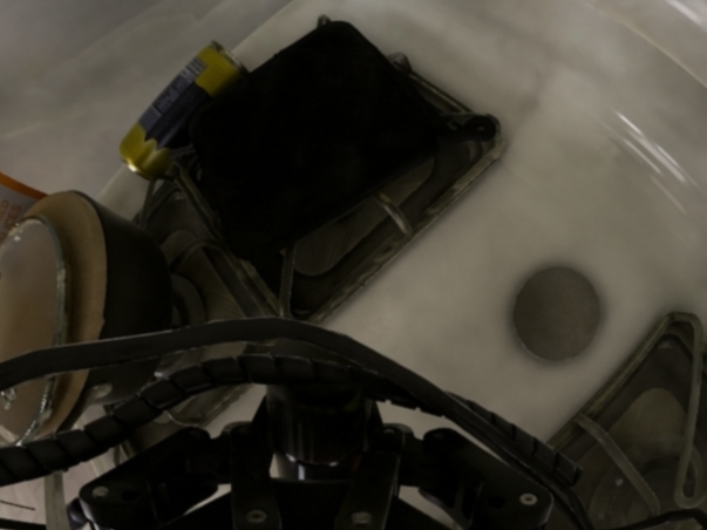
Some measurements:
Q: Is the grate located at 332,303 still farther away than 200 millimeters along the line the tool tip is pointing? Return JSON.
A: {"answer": false}
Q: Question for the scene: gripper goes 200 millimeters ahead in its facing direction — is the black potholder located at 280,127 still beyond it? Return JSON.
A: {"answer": false}
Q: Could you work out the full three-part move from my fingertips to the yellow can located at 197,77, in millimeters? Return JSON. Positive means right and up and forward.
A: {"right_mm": -115, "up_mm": 237, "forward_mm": 136}
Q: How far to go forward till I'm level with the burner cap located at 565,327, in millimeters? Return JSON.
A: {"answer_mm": 34}
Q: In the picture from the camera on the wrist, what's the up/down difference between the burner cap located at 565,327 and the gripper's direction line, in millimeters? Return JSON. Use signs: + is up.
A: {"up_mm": 32}
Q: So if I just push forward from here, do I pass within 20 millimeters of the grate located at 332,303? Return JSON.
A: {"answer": false}
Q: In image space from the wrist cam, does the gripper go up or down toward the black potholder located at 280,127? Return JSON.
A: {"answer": "up"}
